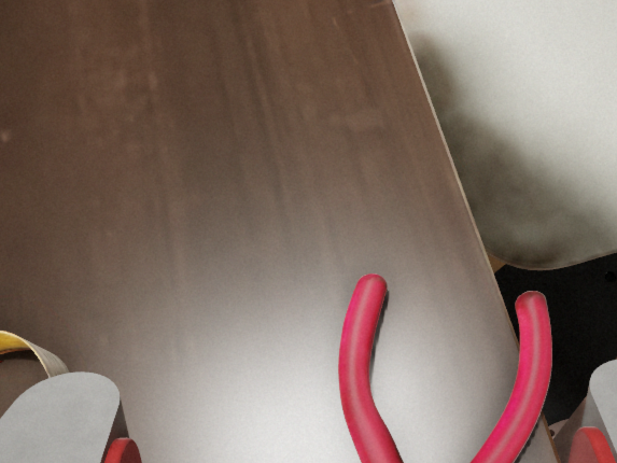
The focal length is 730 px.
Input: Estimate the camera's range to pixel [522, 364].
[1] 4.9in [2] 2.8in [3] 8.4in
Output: 3
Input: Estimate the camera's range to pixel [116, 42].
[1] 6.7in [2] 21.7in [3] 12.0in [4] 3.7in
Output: 3
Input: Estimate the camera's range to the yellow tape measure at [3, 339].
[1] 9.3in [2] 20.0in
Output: 1
